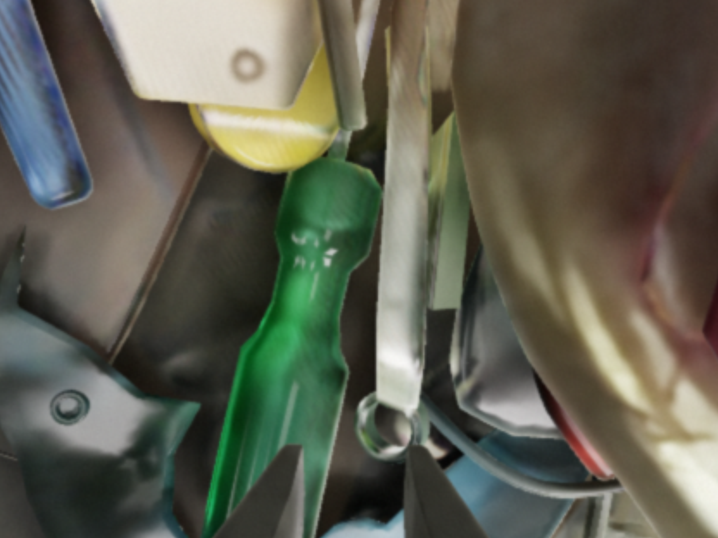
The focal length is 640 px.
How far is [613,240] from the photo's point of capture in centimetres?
10.3

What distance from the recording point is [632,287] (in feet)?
0.335

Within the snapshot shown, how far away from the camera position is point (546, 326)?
0.398ft

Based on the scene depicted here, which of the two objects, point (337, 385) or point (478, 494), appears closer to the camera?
point (337, 385)

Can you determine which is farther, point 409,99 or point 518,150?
point 409,99

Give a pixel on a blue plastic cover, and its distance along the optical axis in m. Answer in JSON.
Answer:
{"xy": [73, 457], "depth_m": 0.152}

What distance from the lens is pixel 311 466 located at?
148 millimetres

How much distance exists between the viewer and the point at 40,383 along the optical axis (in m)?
0.144

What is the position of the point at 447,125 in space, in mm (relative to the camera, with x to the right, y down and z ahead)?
(21, -34, 148)

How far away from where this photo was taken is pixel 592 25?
0.367ft

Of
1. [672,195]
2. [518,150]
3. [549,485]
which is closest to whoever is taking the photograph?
[672,195]

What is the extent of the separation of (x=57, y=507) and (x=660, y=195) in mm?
144

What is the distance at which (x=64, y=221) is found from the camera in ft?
0.481

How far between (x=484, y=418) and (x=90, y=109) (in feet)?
0.388

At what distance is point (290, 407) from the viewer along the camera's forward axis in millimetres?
143

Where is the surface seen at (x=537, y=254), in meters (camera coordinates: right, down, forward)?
(0.033, -0.003, 0.118)

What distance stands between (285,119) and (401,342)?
0.187ft

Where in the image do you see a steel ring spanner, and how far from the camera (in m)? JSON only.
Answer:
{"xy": [409, 52], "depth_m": 0.153}

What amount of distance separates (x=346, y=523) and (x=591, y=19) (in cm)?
13.3

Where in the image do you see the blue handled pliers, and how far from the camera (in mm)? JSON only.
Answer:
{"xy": [0, 28], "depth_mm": 114}
